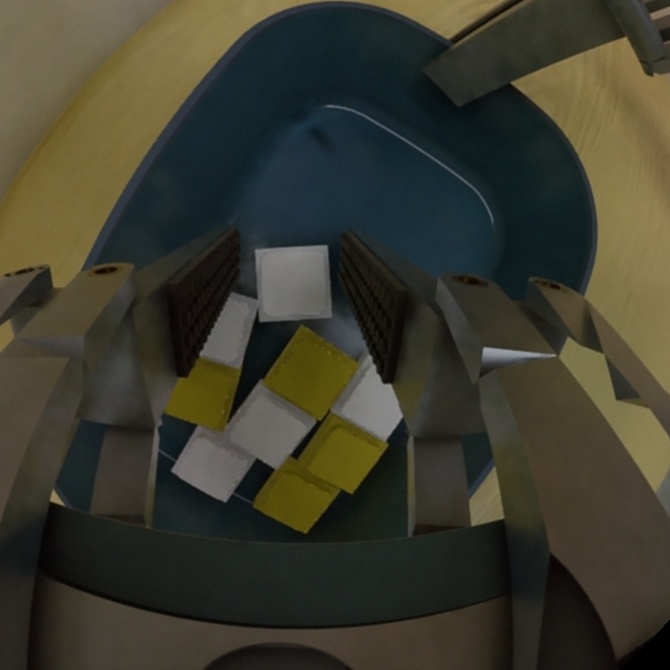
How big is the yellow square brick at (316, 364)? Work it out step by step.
Physical size ≈ 3.1 cm
Opposite edges: (291, 403), (331, 343)
Size in the image = √((331 − 291)² + (403 − 343)²) = 72 px
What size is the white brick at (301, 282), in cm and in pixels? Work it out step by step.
Physical size ≈ 3.1 cm
Opposite edges: (256, 285), (329, 281)
Size in the image = √((329 − 256)² + (285 − 281)²) = 73 px
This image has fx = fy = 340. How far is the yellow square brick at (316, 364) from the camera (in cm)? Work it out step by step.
Depth = focal length × physical size / size in the image = 340 × 3.1 / 72 = 14.6 cm
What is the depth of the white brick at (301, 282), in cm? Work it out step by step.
Depth = focal length × physical size / size in the image = 340 × 3.1 / 73 = 14.4 cm
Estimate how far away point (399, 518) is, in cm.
12.0
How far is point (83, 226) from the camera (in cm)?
15.7
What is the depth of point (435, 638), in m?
0.009
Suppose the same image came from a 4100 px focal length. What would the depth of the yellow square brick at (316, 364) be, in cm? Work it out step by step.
Depth = focal length × physical size / size in the image = 4100 × 3.1 / 72 = 176.5 cm
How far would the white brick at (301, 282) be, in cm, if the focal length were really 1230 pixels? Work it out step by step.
Depth = focal length × physical size / size in the image = 1230 × 3.1 / 73 = 52.2 cm
